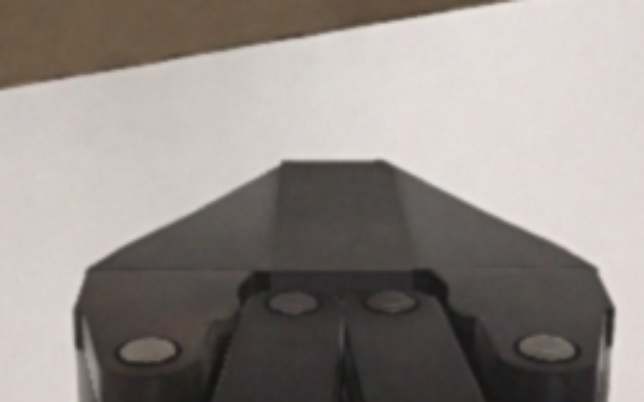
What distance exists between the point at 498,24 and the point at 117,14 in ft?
0.561

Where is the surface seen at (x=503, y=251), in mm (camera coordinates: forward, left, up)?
(108, -16, -4)

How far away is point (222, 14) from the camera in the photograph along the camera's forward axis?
0.112 m

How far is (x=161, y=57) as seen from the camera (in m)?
0.112

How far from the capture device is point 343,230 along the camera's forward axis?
0.112 m

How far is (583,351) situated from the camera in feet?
0.287

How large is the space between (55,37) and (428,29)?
16.8 centimetres

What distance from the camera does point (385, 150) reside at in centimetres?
29.0

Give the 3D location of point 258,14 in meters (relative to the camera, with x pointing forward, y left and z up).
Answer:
(0.112, 0.006, 0.018)

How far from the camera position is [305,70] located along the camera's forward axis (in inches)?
10.91

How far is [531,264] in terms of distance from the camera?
0.105m

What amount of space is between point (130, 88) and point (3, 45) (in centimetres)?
16.7

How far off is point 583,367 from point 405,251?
2.5 cm

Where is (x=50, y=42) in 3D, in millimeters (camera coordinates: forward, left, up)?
(113, 26, 15)

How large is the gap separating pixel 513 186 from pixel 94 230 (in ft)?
0.346

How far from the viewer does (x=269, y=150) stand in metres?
0.290

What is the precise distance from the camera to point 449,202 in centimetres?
12.3
